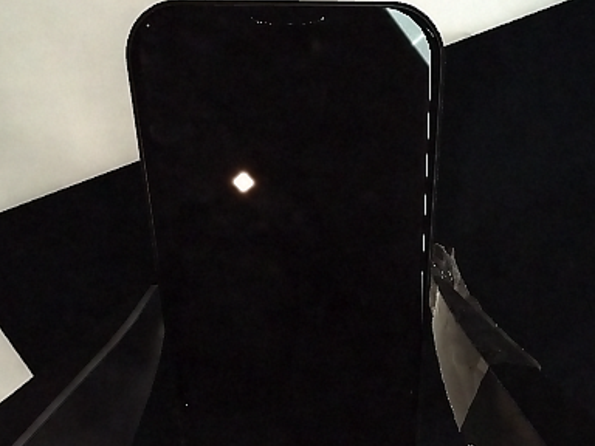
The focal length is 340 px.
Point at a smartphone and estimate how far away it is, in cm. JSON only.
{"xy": [330, 158], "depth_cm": 9.3}
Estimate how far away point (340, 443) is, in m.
0.118
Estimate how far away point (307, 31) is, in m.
0.085
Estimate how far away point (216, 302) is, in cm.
10.2
